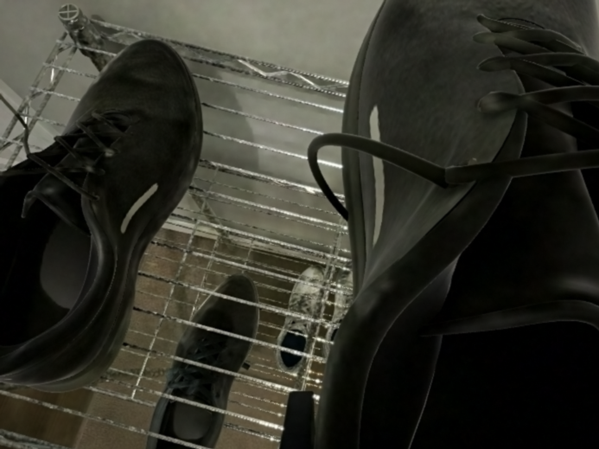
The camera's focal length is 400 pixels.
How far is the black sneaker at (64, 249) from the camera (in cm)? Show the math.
True span ≈ 28.7 cm
Opposite edges: (8, 383), (154, 38)
Span in pixels = sqrt((154 - 8)^2 + (383 - 38)^2) = 375 px
Depth = focal length * true span / span in pixels = 400 * 28.7 / 375 = 30.6 cm
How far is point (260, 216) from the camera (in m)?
1.00
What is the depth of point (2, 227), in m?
0.27
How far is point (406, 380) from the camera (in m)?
0.09
